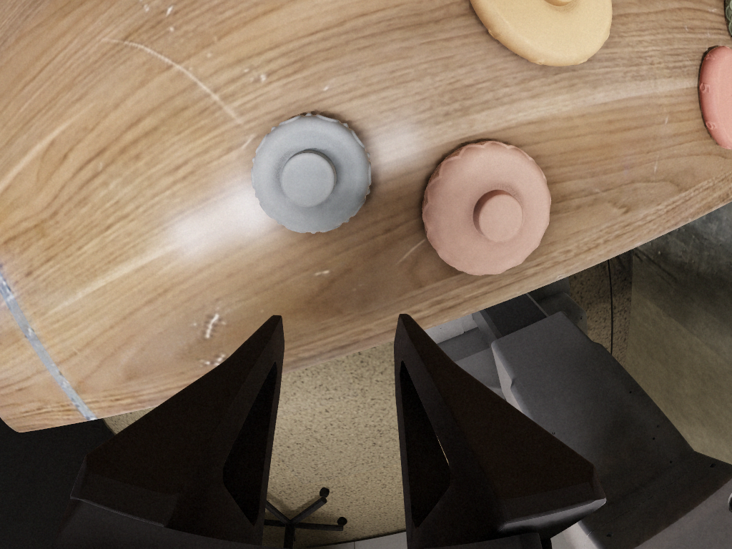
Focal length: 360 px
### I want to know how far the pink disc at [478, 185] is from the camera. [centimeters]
Estimated at 17.4 cm.

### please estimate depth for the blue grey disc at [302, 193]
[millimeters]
Roughly 162 mm.

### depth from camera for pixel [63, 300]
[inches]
Roughly 8.1 in.

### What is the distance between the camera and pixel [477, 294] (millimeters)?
Looks like 219 mm.

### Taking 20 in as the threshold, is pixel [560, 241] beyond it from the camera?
Nope

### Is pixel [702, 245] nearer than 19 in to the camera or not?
Nope

